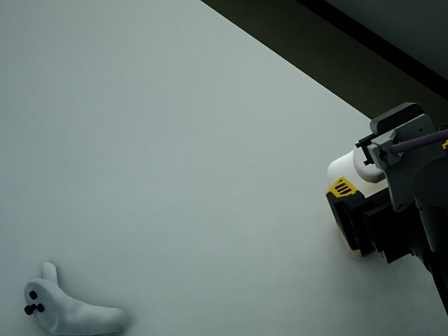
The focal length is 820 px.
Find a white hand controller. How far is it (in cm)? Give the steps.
Position in the image: (67, 322)
Endpoints: (28, 282), (103, 333)
Size in pixels = sqrt((103 - 28)^2 + (333 - 282)^2) = 91 px
Actual size: about 10.7 cm
Depth = focal length * actual size / size in pixels = 820 * 10.7 / 91 = 96.4 cm
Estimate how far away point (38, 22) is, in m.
1.171
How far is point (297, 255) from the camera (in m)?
0.980
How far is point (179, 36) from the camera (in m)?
1.123
